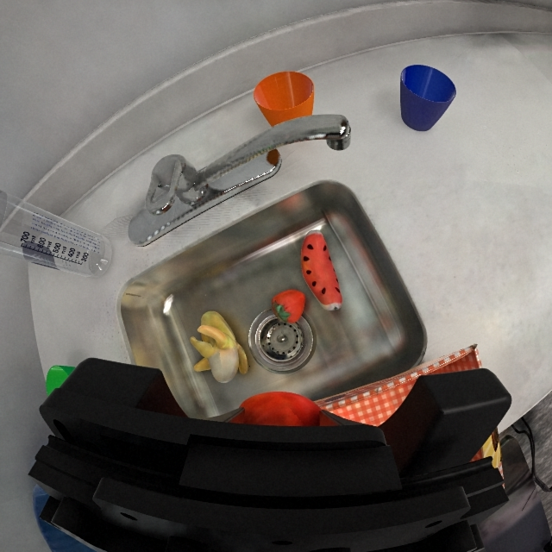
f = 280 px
Between the blue cup @ (431, 94) and the silver sink tap @ (274, 136), the more distant from the lens is the blue cup.
Between the toy banana @ (230, 357) and the clear water bottle @ (40, 233), the more distant from the lens is the toy banana.
Between the faucet lever handle @ (168, 175) and the toy strawberry @ (291, 307), the more distant from the lens is the toy strawberry.
Between the surface at (21, 414) and the surface at (60, 201), the more distant from the lens is the surface at (21, 414).
Between the red toy watermelon slice @ (316, 277) and the surface at (40, 386), the more distant from the lens is the surface at (40, 386).
Between the surface at (513, 243) and the surface at (193, 360), the more distant from the lens is the surface at (193, 360).
